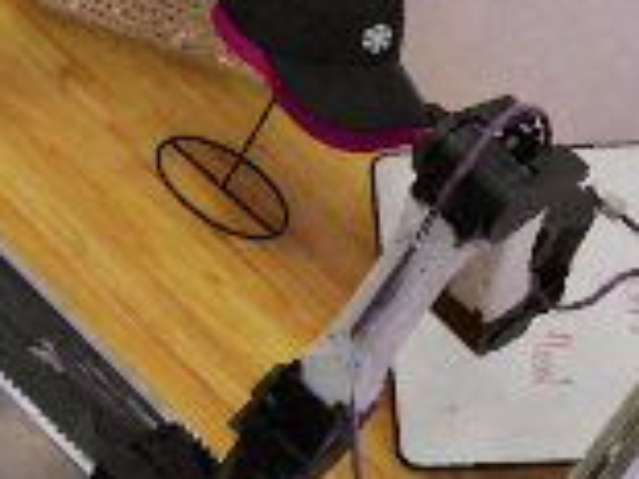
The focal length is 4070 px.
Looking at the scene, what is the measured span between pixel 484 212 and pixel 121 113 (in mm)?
735

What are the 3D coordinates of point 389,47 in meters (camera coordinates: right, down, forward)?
(0.064, -0.176, 3.739)

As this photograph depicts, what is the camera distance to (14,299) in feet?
11.56

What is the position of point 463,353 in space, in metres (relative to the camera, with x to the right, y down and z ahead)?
(0.133, 0.104, 3.746)

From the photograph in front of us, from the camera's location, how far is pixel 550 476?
12.374 ft

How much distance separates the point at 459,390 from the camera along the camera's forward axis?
371.2cm

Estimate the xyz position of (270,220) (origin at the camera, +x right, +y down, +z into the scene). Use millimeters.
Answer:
(-47, -18, 3866)

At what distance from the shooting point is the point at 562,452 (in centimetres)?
365.7

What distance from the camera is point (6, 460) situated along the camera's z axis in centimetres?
332.5

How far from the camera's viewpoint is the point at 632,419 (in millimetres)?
2885

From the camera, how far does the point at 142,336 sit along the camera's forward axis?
11.778 ft

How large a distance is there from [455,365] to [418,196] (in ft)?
1.67

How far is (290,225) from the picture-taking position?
12.730 feet

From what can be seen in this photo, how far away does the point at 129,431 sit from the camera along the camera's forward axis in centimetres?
346.0
